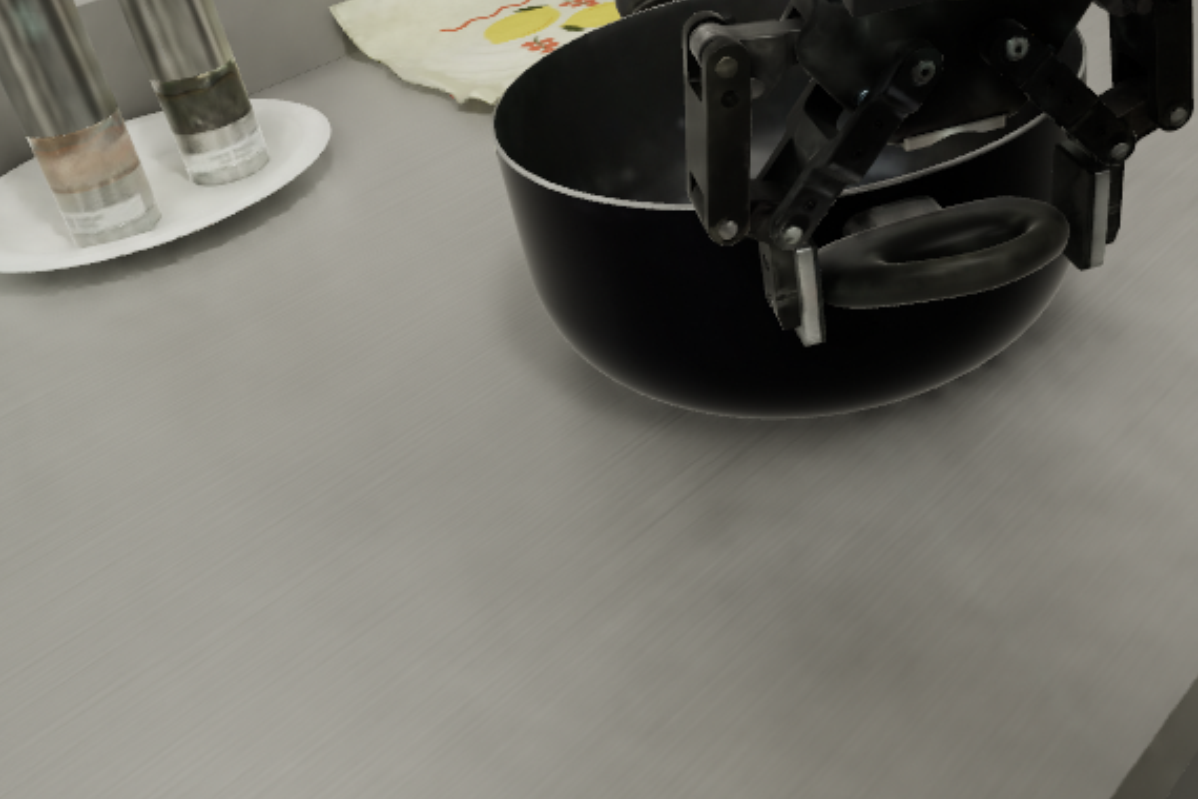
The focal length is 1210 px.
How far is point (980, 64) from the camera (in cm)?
32.5
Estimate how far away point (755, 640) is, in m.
0.38
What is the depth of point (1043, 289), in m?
0.46
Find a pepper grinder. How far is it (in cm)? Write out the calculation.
Position in the image: (223, 114)
Opposite edges: (174, 138), (252, 109)
Size in the image = sqrt((252 - 174)**2 + (138 - 109)**2) = 83 px
Real size ~ 4.9 cm
Depth = focal length * real size / size in the image = 1210 * 4.9 / 83 = 71.4 cm
